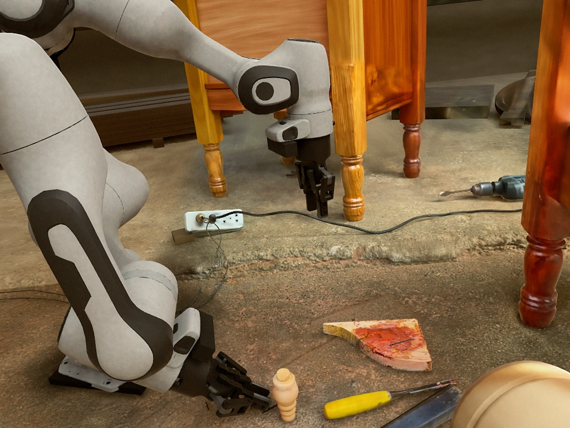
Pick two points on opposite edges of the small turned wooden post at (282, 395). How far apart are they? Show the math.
Real size ≈ 4.1 cm
Edges: (272, 395), (297, 395)
Size in pixels = 297 - 272 = 25 px
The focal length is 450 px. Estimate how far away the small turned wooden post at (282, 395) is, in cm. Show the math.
Depth = focal length × real size / size in pixels = 450 × 4.1 / 25 = 73.8 cm
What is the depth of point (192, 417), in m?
0.780
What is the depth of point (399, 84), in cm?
145.5
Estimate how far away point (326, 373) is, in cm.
84.6
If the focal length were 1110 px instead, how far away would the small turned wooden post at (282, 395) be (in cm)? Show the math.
Depth = focal length × real size / size in pixels = 1110 × 4.1 / 25 = 182.0 cm
